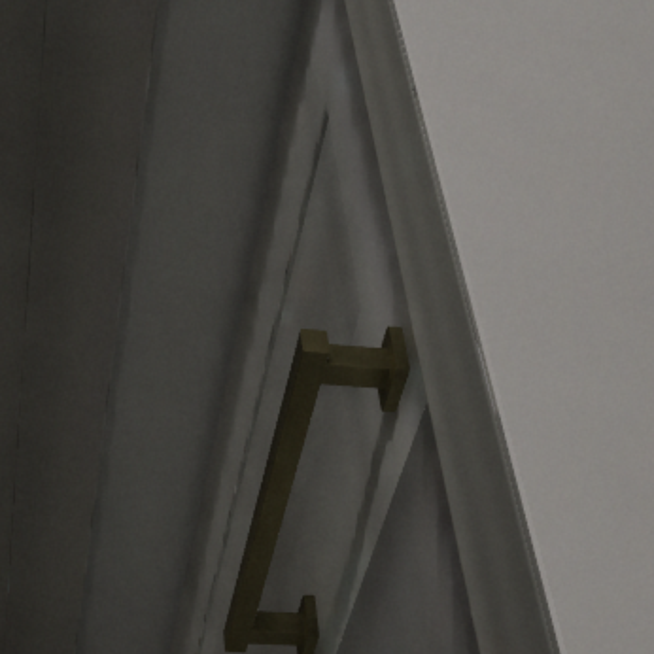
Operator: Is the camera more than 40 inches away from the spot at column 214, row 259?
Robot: no
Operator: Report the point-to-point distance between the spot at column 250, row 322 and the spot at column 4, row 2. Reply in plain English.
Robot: Roughly 7.9 inches.
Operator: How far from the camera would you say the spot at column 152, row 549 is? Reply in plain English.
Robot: Close to 34.6 inches.
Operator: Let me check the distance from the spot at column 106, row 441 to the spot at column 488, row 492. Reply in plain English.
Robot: I get 23.0 inches.
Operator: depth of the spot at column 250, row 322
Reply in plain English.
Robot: Approximately 27.5 inches.
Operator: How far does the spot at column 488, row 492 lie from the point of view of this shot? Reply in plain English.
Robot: Maybe 9.7 inches.
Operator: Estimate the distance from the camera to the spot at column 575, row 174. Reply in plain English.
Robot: Its depth is about 12.1 inches.
